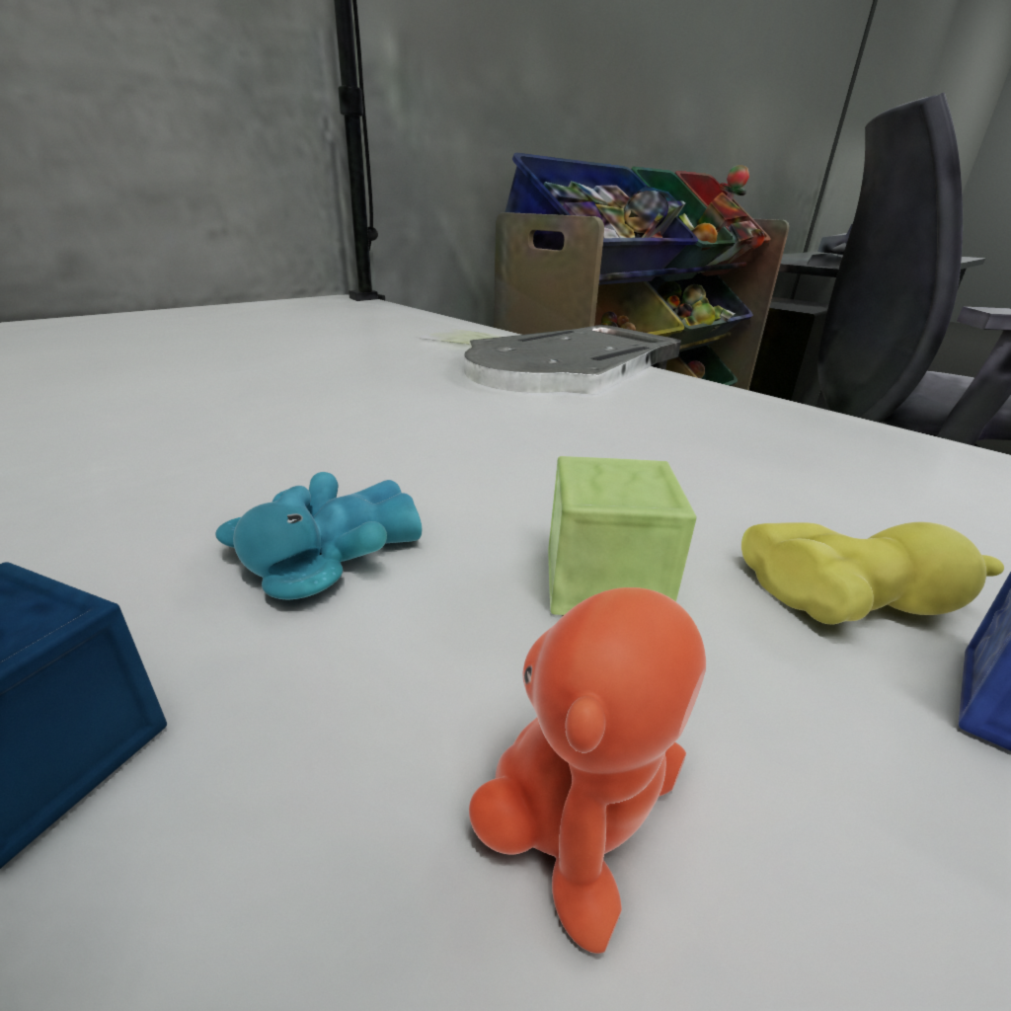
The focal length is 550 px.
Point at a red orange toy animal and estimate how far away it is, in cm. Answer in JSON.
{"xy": [597, 747], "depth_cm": 11.7}
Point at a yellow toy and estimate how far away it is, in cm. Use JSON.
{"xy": [879, 568], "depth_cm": 23.4}
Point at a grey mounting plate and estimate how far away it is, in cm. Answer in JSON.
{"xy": [593, 355], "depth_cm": 59.4}
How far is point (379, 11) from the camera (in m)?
1.018
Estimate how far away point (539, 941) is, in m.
0.136
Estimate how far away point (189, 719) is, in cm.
19.1
